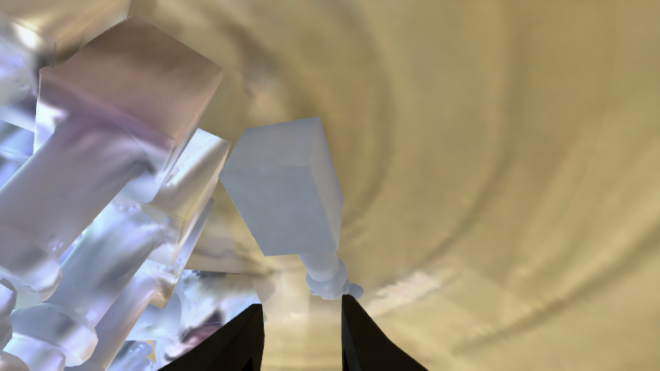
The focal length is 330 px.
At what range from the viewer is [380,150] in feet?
0.32

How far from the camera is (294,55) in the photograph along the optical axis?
82 millimetres

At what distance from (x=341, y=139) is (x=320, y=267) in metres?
0.04

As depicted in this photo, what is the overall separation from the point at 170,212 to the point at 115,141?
2.2cm

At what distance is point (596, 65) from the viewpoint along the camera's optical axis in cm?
5.7

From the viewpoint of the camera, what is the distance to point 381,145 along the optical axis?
0.316 feet

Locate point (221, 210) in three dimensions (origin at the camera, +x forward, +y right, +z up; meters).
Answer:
(0.123, -0.041, -0.010)

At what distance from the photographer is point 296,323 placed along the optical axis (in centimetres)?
14.4

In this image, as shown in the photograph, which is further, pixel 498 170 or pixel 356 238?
pixel 356 238

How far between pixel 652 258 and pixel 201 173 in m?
0.10

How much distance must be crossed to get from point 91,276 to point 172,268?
3.0 cm

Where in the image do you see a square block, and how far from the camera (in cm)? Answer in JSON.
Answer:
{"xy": [159, 90], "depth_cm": 6.8}

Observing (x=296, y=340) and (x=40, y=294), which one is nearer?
(x=40, y=294)

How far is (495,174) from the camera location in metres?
0.08

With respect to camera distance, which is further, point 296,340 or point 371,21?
point 296,340

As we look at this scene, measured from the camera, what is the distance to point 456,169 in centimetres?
9.0

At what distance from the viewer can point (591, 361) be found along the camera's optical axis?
84mm

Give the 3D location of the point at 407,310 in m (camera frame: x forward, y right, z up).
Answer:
(0.123, 0.029, -0.047)
